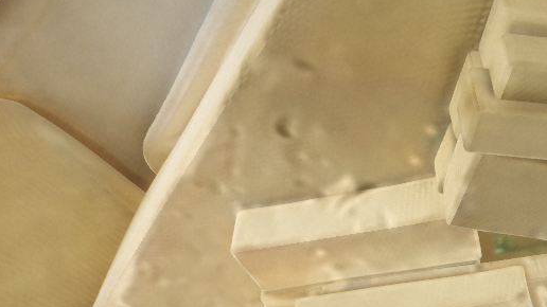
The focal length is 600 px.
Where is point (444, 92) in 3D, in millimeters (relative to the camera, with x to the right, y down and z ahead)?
(31, -11, 106)

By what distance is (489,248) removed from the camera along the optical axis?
0.431ft

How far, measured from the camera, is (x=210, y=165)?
12.5cm

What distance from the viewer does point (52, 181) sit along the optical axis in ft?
0.698

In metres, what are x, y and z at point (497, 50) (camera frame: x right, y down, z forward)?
(0.034, -0.016, 0.086)

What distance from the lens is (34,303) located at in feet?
0.620

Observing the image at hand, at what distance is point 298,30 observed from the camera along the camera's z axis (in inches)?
4.01

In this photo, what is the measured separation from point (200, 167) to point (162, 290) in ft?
0.148

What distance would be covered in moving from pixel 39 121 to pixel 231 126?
0.420 ft

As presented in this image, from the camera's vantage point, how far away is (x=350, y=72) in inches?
4.17

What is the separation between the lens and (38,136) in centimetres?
21.7

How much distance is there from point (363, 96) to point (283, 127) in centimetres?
1.7

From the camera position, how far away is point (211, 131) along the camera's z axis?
119mm

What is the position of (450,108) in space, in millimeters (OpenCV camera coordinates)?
(33, -8, 107)

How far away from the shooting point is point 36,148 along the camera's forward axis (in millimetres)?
214

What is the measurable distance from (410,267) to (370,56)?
4.7cm
